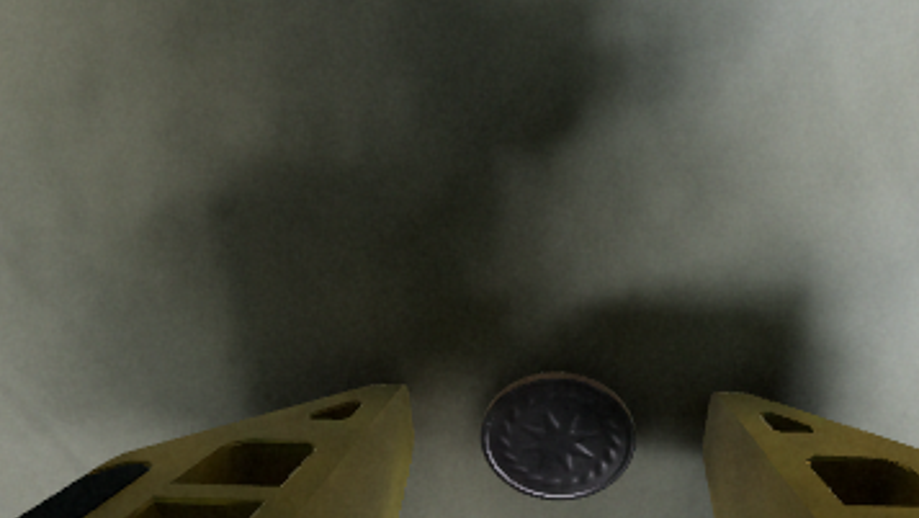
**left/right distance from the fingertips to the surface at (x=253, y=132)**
Left: 4.0 cm

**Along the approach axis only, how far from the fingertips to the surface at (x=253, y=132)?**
0.5 cm

